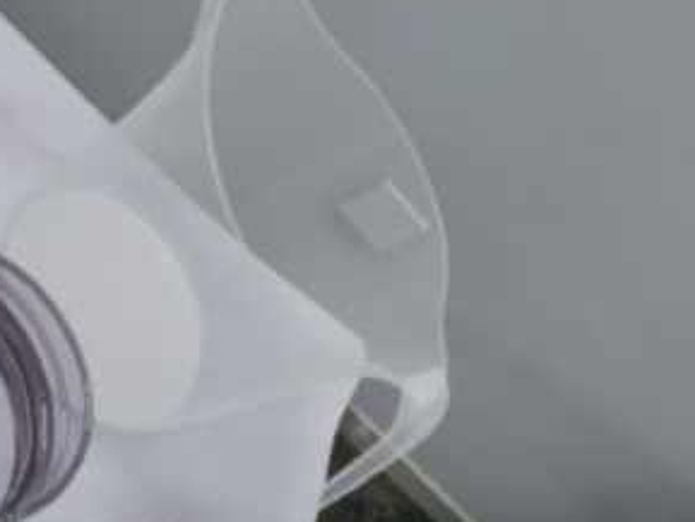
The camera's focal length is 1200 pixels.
Along the camera's viewing axis, the clear plastic measuring jug near (229, 186) is 0.58 metres out.
From the lens, the spot at pixel (554, 479) is about 1.87 metres away.
Along the camera's viewing axis, the spot at pixel (626, 424) is 1.74 metres out.
From the viewpoint of this photo, the spot at pixel (643, 494) is 1.85 metres away.
From the lens, the spot at pixel (559, 369) is about 1.69 metres away.
From the viewpoint of this photo, the spot at pixel (676, 309) is 1.57 metres away.
